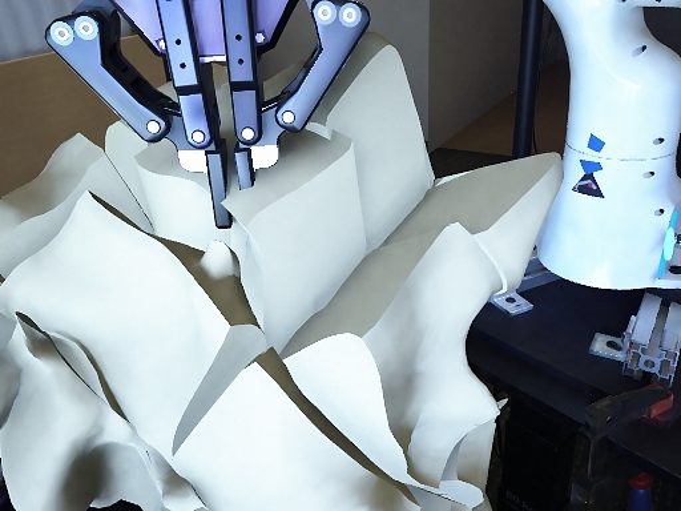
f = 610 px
1. Let me know the depth of the surface at (197, 165).
10.6 inches
2. Depth estimate for the surface at (214, 117), please.
10.8 inches
3. Find the depth of the surface at (119, 336).
11.7 inches
